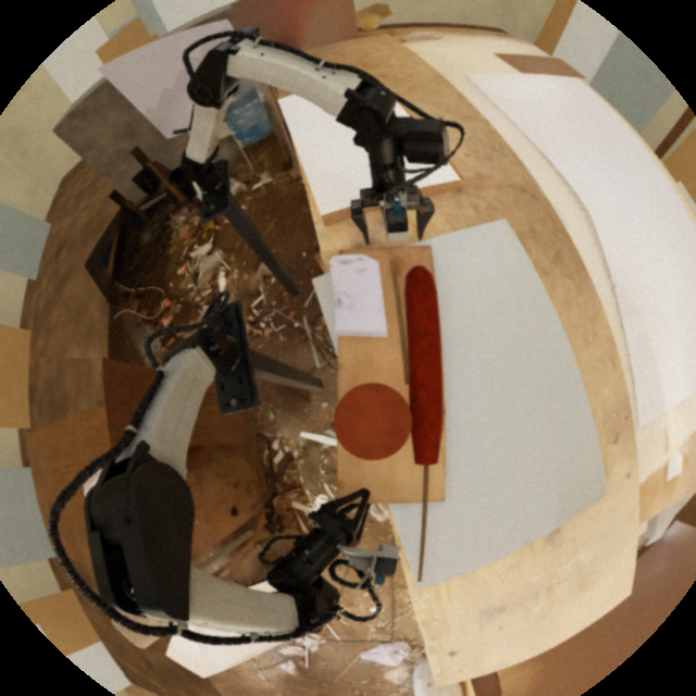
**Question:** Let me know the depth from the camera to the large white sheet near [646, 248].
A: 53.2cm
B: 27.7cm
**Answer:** A

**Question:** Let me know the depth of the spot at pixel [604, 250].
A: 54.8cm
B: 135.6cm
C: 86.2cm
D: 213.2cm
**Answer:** A

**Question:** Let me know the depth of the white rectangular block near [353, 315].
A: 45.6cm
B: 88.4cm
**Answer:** A

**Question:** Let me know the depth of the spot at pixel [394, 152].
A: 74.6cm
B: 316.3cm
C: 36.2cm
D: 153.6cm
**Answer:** C

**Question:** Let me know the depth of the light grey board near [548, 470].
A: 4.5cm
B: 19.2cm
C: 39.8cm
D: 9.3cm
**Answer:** C

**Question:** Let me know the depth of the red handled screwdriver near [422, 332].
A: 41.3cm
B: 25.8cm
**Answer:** A

